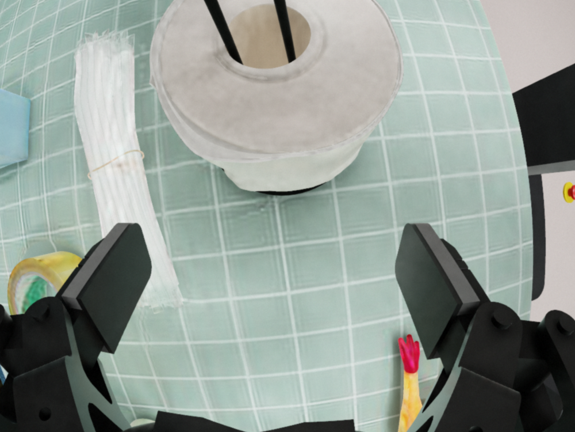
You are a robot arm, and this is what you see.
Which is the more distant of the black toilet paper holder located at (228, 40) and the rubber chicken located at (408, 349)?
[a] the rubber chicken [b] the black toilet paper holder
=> a
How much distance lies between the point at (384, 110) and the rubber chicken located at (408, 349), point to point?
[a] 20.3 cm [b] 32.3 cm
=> a
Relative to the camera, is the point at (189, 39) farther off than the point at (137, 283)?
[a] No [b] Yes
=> b
